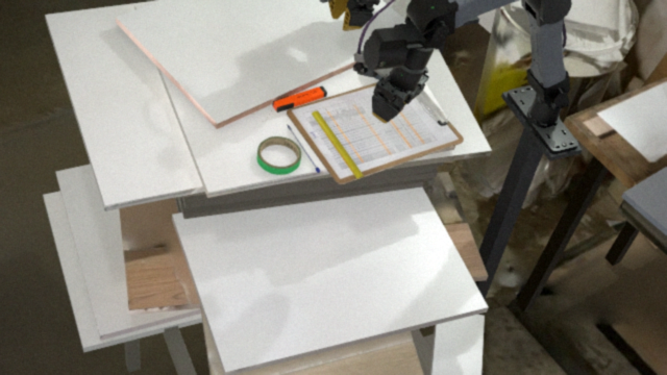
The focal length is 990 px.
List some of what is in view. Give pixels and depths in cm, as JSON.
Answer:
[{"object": "green tape roll", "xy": [294, 167], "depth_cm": 197.9}, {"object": "yellow tube", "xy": [321, 124], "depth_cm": 207.8}, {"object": "orange highlighter", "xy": [301, 97], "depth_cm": 211.0}, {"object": "clipboard", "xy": [376, 139], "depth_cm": 207.8}]

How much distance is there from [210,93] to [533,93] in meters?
0.720

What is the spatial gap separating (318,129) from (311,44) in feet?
0.840

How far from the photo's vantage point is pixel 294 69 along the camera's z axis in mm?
2164

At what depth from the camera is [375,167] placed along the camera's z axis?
2024mm

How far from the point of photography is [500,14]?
3008 millimetres

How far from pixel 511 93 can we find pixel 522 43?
0.822 meters

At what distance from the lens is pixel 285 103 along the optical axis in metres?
2.091

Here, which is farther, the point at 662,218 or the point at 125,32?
the point at 662,218

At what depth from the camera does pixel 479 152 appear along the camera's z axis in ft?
7.156

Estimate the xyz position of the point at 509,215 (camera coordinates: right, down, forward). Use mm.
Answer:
(422, 66, 2368)

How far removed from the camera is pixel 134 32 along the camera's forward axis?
85.33 inches

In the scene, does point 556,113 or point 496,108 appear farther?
point 496,108

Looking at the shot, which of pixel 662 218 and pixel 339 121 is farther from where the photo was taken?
pixel 662 218

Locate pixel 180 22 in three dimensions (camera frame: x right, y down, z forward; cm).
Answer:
(-34.2, -37.0, 221.2)

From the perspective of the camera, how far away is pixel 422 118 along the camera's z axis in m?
2.140

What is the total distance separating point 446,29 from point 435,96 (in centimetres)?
54.8

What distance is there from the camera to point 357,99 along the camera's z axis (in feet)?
7.055
